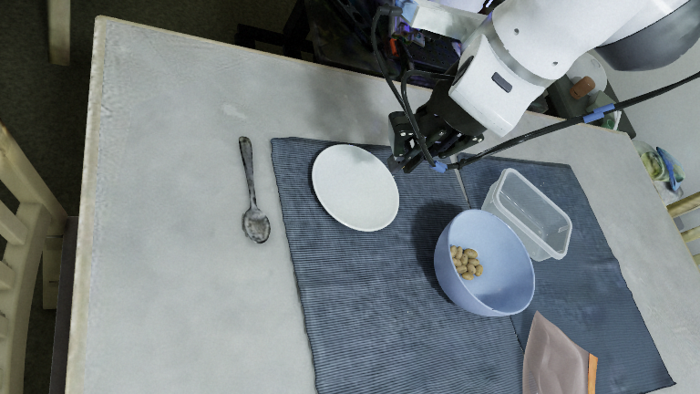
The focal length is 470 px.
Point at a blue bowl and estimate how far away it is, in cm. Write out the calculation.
Position in the image: (495, 291)
Edges: (445, 228), (525, 308)
Apparent size = √((525 − 445)² + (308 − 228)²) = 113 px
Real size ≈ 15.1 cm
Depth = focal length × real size ÷ apparent size = 470 × 15.1 ÷ 113 = 62.8 cm
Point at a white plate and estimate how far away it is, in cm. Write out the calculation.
Position in the image: (370, 195)
Edges: (320, 152), (390, 222)
Apparent size = √((390 − 320)² + (222 − 152)²) = 99 px
Real size ≈ 13.8 cm
Depth = focal length × real size ÷ apparent size = 470 × 13.8 ÷ 99 = 65.5 cm
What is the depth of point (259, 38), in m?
1.69
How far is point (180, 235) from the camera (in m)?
0.52
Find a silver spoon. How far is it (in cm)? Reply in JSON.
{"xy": [254, 222], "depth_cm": 56.6}
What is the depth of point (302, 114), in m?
0.69
